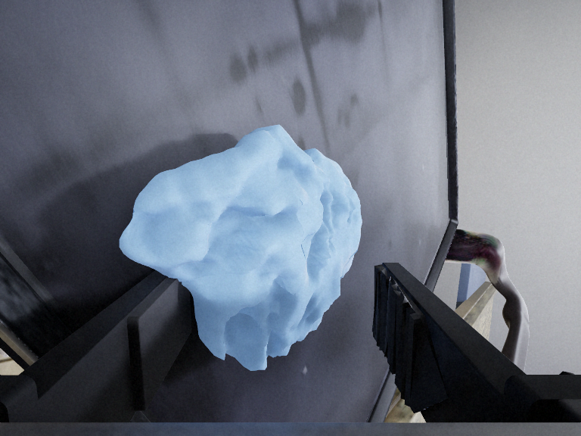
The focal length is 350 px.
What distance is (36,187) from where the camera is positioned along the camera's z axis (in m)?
0.105

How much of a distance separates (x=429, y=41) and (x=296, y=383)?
1.247 ft

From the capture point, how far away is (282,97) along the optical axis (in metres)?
0.196

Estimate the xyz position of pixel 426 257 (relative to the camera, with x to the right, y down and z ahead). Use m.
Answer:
(0.186, 0.054, 0.485)

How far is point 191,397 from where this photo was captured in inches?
6.45

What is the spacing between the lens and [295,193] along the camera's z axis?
0.130m

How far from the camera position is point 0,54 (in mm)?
95

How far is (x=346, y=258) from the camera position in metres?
0.173

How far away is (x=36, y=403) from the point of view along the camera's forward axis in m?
0.059

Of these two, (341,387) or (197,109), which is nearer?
(197,109)

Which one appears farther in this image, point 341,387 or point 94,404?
point 341,387

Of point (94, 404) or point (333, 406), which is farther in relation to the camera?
point (333, 406)

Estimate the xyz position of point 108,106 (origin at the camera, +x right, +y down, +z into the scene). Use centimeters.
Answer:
(-6.2, -3.8, 12.0)

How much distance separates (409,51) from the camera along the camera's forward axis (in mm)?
350

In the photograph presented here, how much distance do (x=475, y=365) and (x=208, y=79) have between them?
142 millimetres

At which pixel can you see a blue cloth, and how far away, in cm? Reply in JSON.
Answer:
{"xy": [199, 228], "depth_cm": 10.6}

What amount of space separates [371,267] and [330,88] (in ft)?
0.552

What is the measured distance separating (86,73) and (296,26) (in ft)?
0.416
